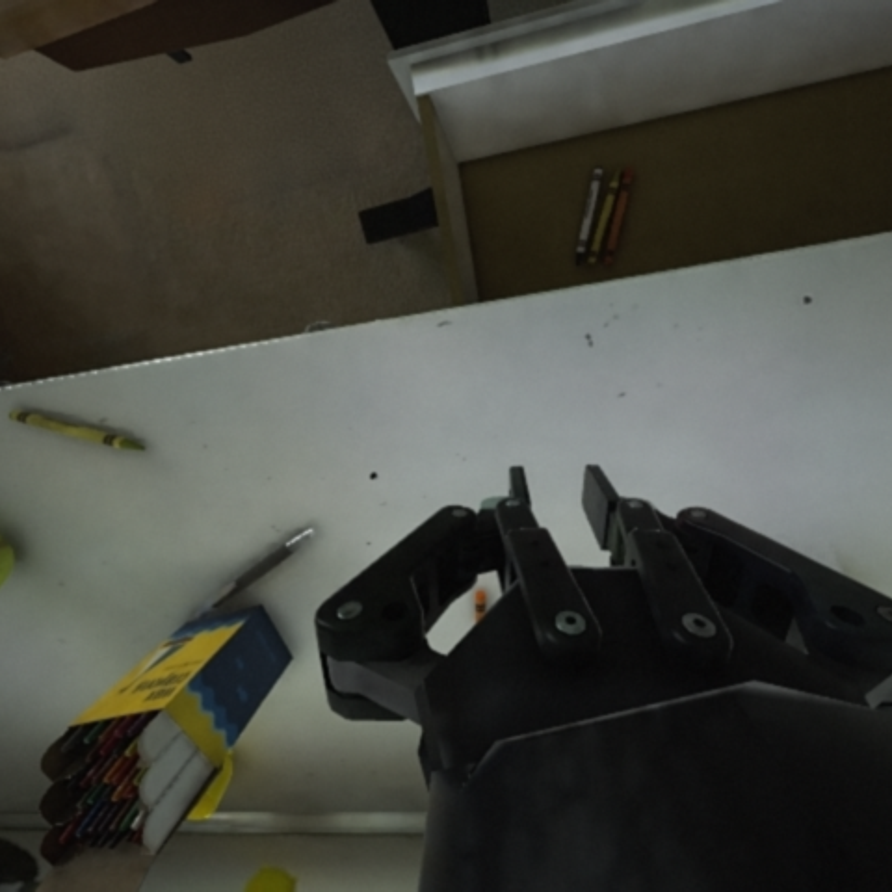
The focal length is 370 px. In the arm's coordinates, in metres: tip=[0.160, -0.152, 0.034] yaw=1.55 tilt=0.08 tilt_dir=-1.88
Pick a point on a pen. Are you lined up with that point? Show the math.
Pen: at (249, 580)
Where the gripper would land: (544, 443)
Error right in the image: about -0.211 m
Error up in the image: about -0.108 m
Image right, in the arm's axes = (cos(yaw), sin(yaw)) = (cos(1.55), sin(1.55)) = (0.021, 1.000)
Image up, in the arm's axes = (-sin(yaw), cos(yaw)) = (-1.000, 0.021)
Move = error right * image right + error up * image up = -0.211 * (0.021, 1.000) + (-0.108) * (-1.000, 0.021) = (0.104, -0.213) m
Target = tip + move = (0.160, -0.152) + (0.104, -0.213) = (0.264, -0.365) m
Distance to move = sqrt(0.104^2 + (-0.213)^2) = 0.237 m
Lined up (within 0.02 m)? 0.237 >= 0.02, so no
